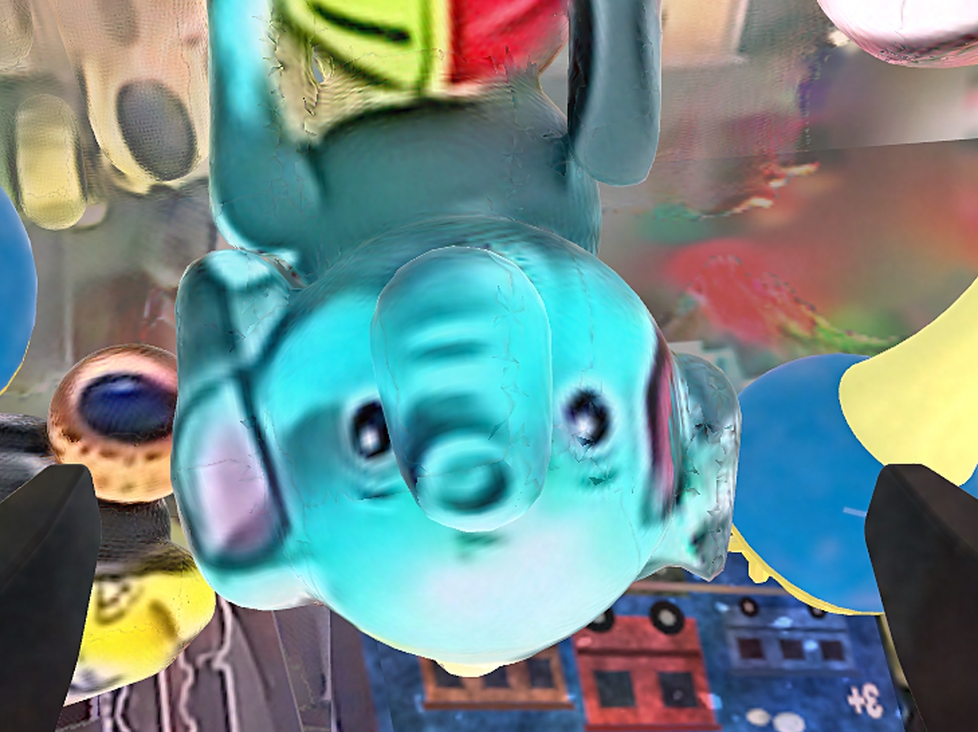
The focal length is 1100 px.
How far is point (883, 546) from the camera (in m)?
0.120
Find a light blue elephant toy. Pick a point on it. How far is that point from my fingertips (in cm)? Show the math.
Where the fingertips would meet: at (483, 501), depth ≈ 12.4 cm
Light blue elephant toy: at (454, 431), depth ≈ 9.1 cm
Ahead = object depth - fingertip depth = 9.1 - 12.4 = -3.3 cm
Right of the fingertips ≈ -0.4 cm
Down from the fingertips ≈ -0.9 cm
Straight-line distance = √(ahead² + right² + down²) = √((-3.3)² + (-0.4)² + (-0.9)²) = 3.4 cm
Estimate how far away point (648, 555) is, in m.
0.128
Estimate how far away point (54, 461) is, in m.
0.257
